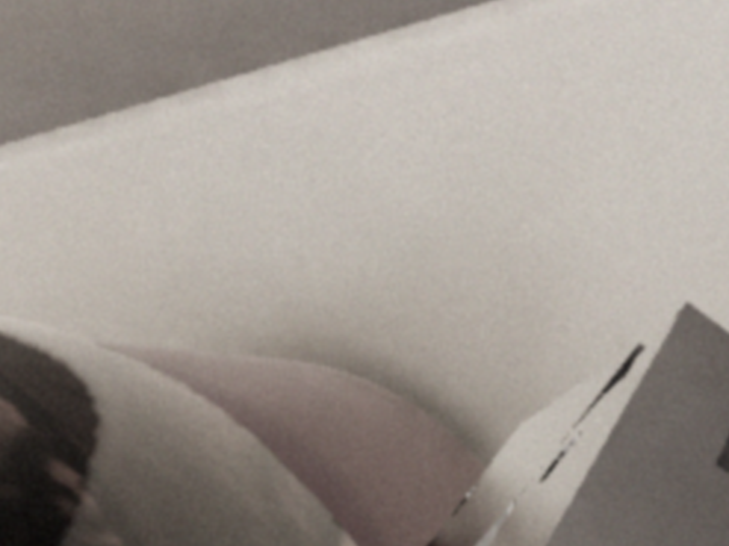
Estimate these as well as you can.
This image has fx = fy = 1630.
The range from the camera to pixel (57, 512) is 8 in.
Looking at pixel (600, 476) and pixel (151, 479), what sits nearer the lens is pixel (600, 476).
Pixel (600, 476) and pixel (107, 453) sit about 5 in from each other.
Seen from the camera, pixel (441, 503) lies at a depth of 14 in.
